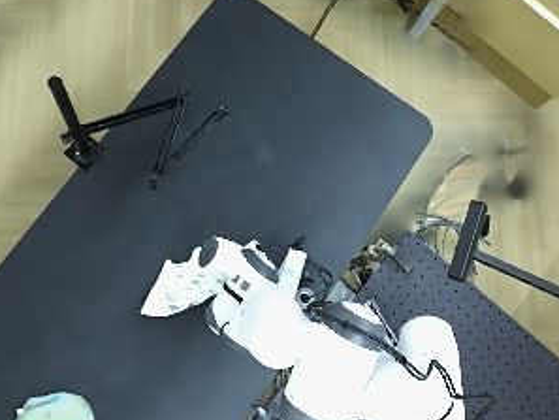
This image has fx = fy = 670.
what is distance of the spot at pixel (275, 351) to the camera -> Close to 1.02 metres.
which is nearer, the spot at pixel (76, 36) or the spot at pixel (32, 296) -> That's the spot at pixel (32, 296).
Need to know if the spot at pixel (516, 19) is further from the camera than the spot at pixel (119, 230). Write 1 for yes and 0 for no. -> 1
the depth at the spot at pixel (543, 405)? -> The camera is 1.67 metres from the spot at pixel (543, 405).
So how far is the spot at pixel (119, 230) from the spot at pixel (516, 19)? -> I'd say 1.59 metres.
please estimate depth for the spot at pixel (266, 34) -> 1.79 metres.
